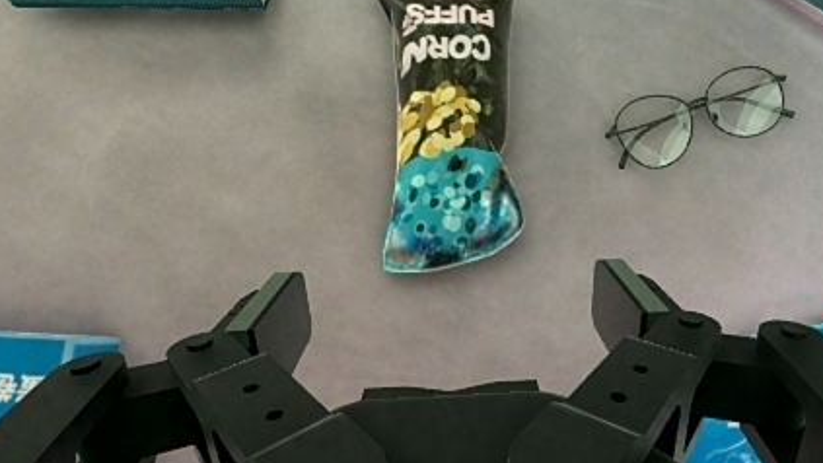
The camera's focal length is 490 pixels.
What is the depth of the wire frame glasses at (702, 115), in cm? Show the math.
Physical span ≈ 12.1 cm
Edge pixels: (620, 142), (781, 89)
Apparent span = √((781 − 620)² + (142 − 89)²) = 169 px
Distance = focal length × physical span ÷ apparent span = 490 × 12.1 ÷ 169 = 35.1 cm
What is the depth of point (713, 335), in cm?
9.8
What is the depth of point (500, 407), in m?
0.080
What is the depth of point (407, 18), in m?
0.315
